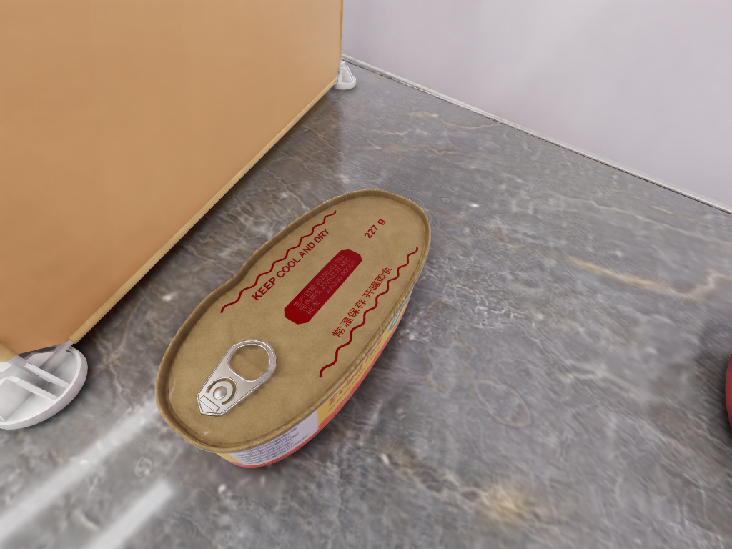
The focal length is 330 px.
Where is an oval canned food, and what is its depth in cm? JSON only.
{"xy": [328, 309], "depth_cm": 14.2}
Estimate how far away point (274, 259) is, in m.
0.16
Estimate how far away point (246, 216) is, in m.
0.24
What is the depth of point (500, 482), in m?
0.14
